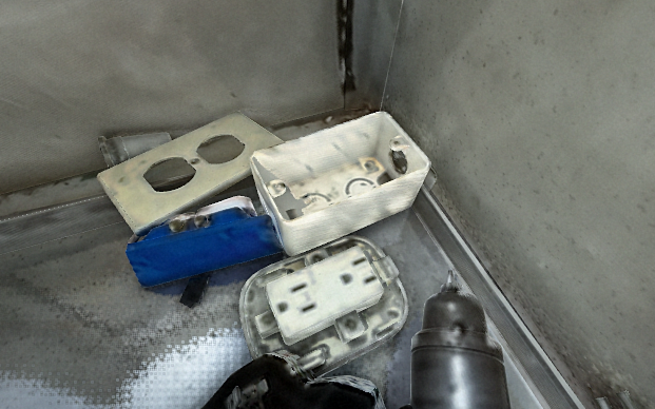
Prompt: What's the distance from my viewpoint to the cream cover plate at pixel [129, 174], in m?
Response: 0.229 meters

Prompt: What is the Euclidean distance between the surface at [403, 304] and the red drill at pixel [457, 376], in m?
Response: 0.071 meters

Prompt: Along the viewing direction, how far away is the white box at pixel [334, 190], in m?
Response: 0.257 meters

